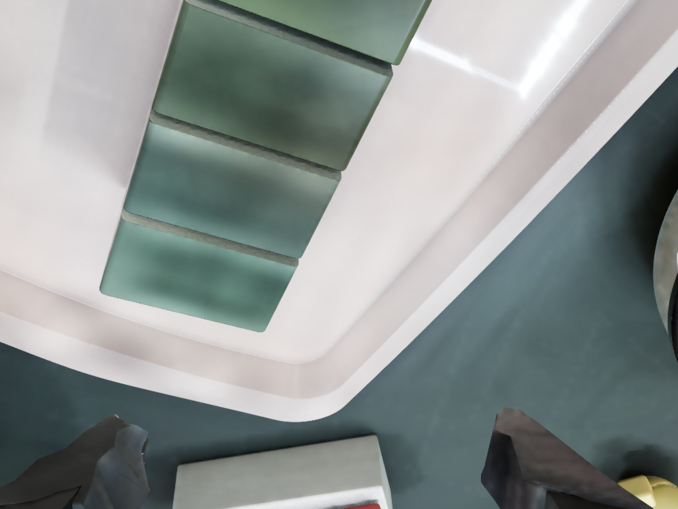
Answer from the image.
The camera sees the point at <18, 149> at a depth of 18.2 cm.
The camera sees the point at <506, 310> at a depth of 23.1 cm.
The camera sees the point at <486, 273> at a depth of 22.1 cm.
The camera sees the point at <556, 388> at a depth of 25.7 cm.
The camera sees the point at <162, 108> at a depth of 13.5 cm.
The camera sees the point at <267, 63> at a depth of 13.1 cm.
